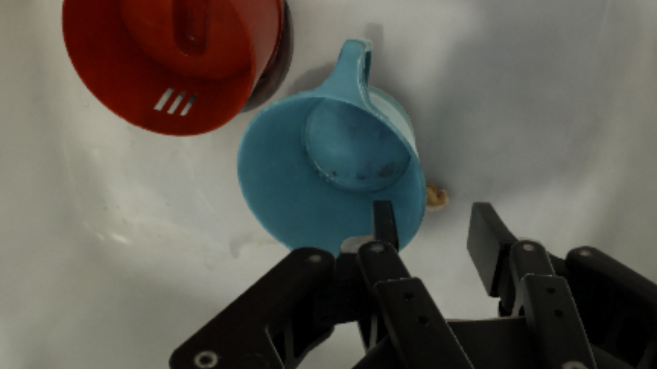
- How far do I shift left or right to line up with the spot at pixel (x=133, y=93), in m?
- It comes to 0.176 metres to the left.
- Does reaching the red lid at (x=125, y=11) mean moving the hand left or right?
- Confirmed: left.
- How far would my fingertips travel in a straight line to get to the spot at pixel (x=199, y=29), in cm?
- 19.7 centimetres from the fingertips.
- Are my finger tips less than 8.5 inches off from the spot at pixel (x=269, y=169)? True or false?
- True
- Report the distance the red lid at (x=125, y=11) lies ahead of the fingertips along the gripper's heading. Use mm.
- That'd be 103 millimetres.
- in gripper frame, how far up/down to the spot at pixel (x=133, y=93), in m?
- It's 0.040 metres up in the gripper's frame.
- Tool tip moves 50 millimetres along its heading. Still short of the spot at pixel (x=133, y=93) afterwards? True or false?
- True
